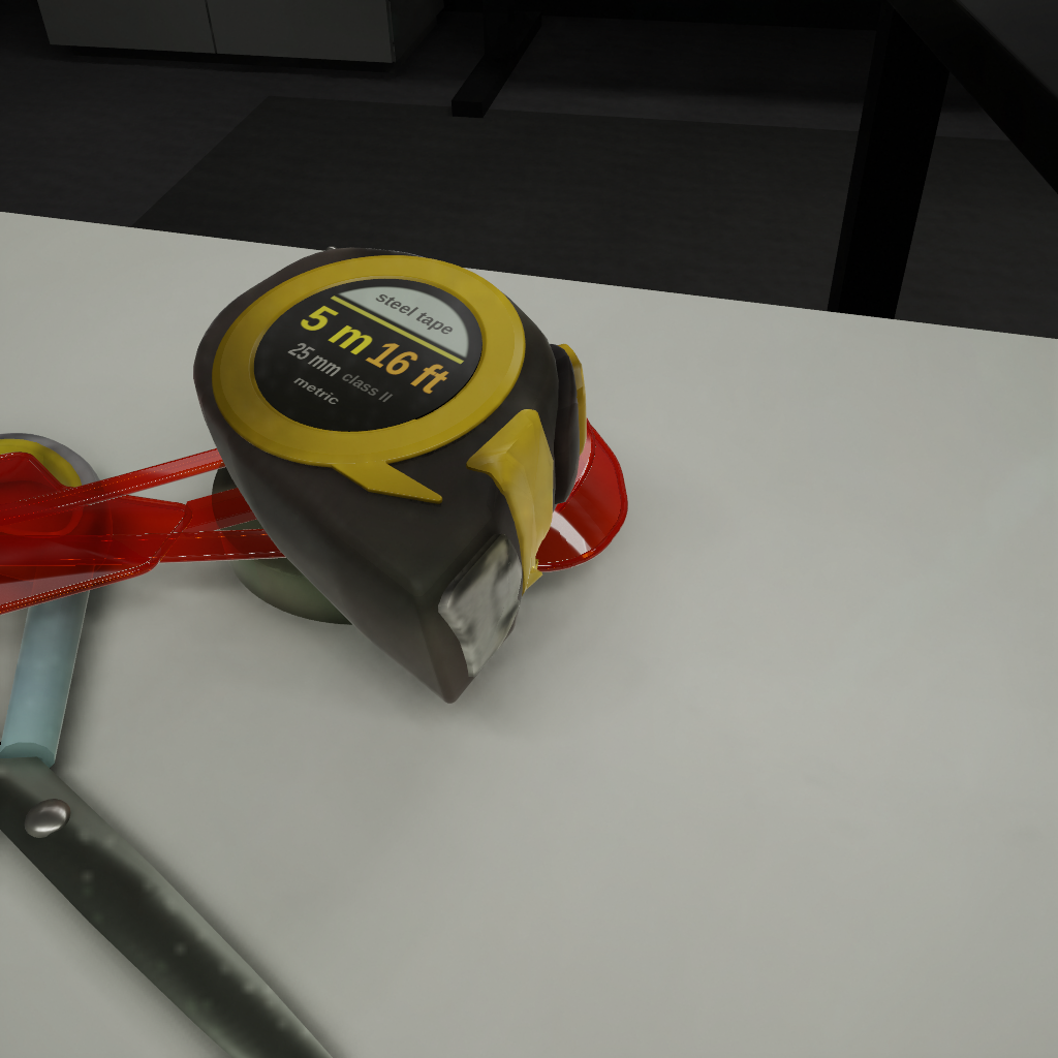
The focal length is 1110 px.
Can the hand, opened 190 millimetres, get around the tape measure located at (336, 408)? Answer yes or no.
yes

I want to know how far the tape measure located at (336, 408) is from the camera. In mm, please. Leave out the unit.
197

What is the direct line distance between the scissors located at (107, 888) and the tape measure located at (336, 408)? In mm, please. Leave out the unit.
91

